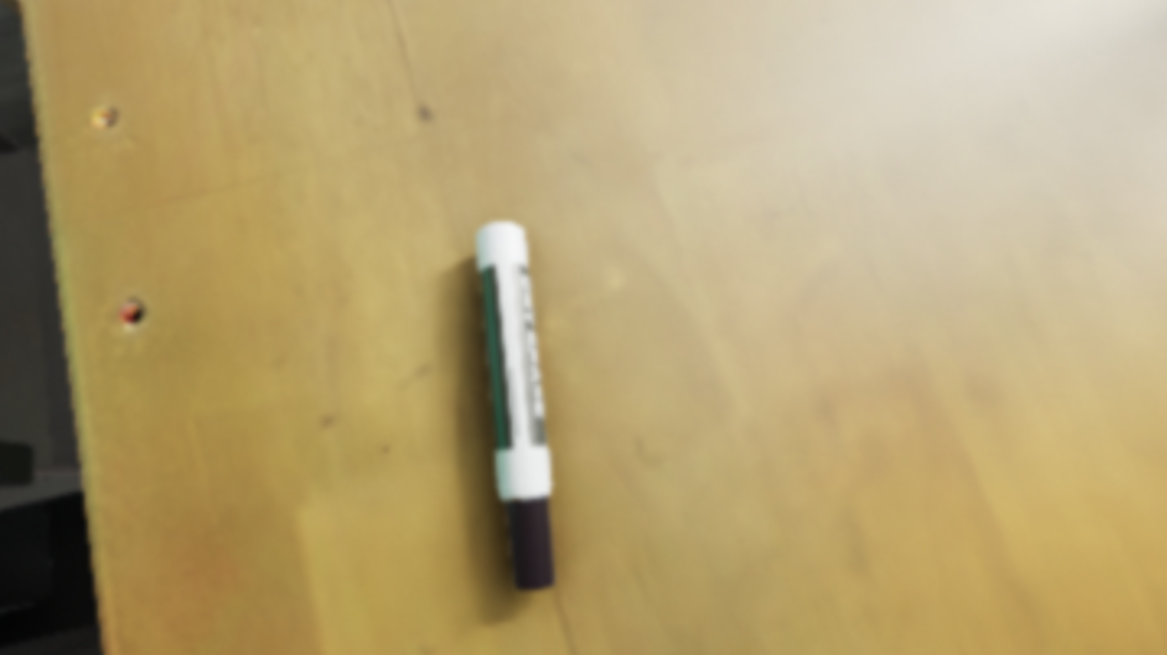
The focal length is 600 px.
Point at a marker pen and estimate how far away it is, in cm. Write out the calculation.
Location: (523, 395)
Edge pixels: (500, 222), (525, 497)
Apparent size = √((525 - 500)² + (497 - 222)²) = 276 px
Actual size ≈ 9.2 cm
Distance from the camera = focal length · actual size / apparent size = 600 · 9.2 / 276 = 20.0 cm
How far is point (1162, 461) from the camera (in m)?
0.21
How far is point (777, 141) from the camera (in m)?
0.23
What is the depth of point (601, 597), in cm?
19.5
